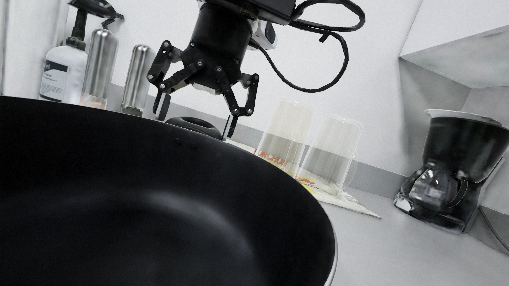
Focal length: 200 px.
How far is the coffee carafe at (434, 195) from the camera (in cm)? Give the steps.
Real size ≈ 11.9 cm
Opposite edges: (428, 209), (446, 173)
Apparent size = √((446 - 428)² + (209 - 173)²) = 40 px
Depth = focal length · real size / apparent size = 200 · 11.9 / 40 = 59.5 cm
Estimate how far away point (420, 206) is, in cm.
60.8
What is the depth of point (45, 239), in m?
0.16
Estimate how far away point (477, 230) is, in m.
0.61
